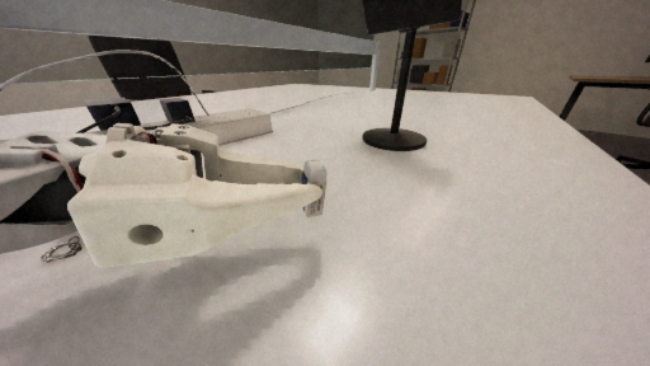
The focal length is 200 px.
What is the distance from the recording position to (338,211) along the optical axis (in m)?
0.19

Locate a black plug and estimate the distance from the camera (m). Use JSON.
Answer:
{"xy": [173, 112], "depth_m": 0.307}

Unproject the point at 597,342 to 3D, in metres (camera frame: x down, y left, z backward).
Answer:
(0.079, -0.135, -0.101)

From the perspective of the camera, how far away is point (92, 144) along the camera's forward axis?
4.07 inches

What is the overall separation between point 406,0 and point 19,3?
43.6 cm

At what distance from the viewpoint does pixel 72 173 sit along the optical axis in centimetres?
8.0

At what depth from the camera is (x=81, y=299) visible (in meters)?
0.12

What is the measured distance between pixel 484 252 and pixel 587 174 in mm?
237

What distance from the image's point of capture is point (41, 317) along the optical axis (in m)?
0.11

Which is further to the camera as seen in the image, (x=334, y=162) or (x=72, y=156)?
(x=334, y=162)

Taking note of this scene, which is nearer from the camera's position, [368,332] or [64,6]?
[368,332]

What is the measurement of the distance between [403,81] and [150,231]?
34.6 centimetres

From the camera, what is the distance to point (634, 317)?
0.362 feet

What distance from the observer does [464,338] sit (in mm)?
102

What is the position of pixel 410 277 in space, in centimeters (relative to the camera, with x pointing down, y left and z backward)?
(6.1, -5.5, -13.2)

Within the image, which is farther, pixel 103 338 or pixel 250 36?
pixel 250 36

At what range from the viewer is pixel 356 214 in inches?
7.38

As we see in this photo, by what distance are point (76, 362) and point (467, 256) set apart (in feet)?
0.74
